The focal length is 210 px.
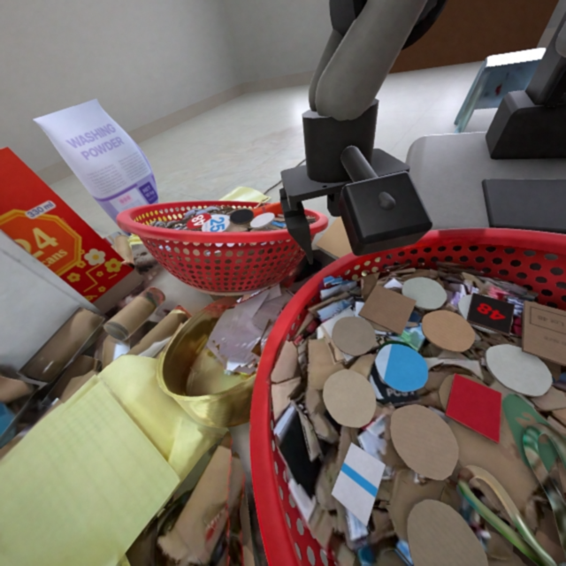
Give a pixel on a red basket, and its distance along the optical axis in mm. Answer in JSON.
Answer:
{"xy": [125, 218], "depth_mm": 370}

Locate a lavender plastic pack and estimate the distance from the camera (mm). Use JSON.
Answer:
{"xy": [99, 158], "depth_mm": 673}

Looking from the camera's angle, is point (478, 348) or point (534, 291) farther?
point (534, 291)

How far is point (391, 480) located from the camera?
8.10 inches

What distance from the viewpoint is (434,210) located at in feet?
1.244

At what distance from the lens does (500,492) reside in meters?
0.181

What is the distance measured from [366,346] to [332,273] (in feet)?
0.404

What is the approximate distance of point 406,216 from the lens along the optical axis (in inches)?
4.67

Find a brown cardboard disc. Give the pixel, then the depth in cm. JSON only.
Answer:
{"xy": [356, 397], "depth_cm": 24.4}

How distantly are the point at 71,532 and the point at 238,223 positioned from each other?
0.491 meters

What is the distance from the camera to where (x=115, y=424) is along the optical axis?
1.034ft

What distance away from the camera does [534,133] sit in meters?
0.394

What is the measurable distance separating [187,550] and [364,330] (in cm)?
34.3

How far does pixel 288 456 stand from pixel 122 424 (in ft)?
0.861

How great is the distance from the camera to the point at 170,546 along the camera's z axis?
25.9 centimetres

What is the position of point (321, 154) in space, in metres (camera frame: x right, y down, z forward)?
(0.030, -0.101, 0.165)

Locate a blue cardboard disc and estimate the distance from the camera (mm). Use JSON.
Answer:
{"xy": [412, 369], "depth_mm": 247}

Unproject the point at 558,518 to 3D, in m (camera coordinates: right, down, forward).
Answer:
(0.219, 0.187, 0.168)

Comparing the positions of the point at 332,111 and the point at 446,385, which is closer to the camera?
the point at 332,111

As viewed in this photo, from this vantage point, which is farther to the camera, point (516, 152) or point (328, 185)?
point (516, 152)

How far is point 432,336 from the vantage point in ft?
0.889
